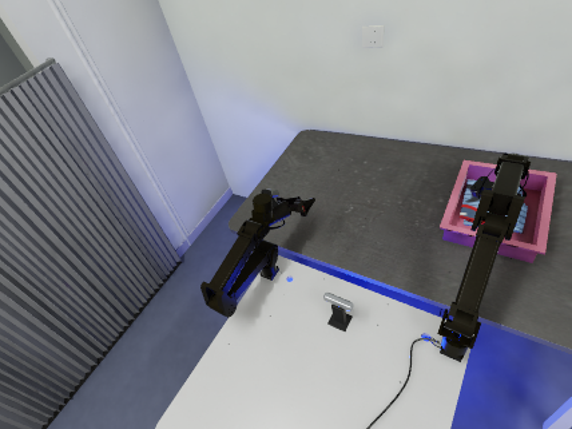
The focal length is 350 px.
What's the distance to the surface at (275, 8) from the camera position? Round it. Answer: 1.5 m
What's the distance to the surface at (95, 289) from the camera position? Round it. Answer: 1.8 m
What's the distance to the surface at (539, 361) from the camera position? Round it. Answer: 1.7 m
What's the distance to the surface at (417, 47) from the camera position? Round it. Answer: 1.4 m
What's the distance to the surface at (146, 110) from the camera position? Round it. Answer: 1.9 m
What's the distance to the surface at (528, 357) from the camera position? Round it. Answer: 1.8 m
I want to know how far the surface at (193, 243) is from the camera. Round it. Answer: 2.5 m
